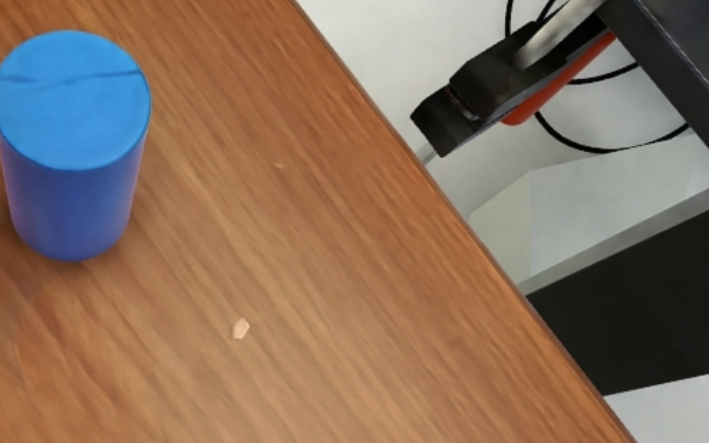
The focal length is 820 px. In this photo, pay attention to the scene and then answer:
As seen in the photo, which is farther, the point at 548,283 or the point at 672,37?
the point at 548,283

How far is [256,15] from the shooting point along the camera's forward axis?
24.3cm

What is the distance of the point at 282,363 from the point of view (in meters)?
0.21

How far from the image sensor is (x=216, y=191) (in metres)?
0.22

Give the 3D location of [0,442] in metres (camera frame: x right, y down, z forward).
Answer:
(-0.081, 0.051, 0.184)

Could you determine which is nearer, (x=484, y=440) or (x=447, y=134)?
(x=484, y=440)

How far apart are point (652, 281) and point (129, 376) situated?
331 millimetres

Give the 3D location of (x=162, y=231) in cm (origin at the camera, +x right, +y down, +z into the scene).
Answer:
(-5.0, 0.3, 21.3)

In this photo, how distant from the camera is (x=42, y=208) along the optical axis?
16.8 centimetres

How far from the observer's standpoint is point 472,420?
224 mm

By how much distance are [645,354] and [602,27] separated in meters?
0.24

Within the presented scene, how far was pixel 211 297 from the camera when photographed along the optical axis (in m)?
0.21

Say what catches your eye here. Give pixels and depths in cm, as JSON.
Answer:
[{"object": "blue cylinder block", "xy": [42, 118], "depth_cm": 14.9}]

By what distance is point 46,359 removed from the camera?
19.3 centimetres

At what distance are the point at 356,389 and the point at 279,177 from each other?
0.06 m

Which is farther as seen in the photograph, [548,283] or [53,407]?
[548,283]

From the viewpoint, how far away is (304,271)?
0.728 ft
